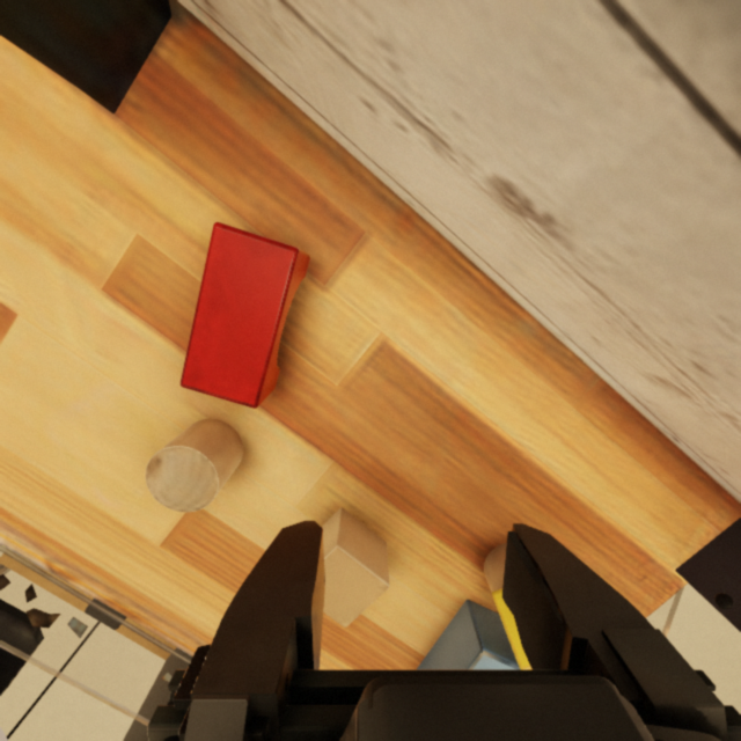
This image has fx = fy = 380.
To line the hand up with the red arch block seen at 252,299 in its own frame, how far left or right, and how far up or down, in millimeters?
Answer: left: 54 millimeters, up: 72 millimeters
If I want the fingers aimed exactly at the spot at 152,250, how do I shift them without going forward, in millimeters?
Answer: left: 103 millimeters, up: 90 millimeters
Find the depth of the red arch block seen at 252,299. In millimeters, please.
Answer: 131 millimeters
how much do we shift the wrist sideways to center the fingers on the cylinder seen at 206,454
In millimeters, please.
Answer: left: 76 millimeters
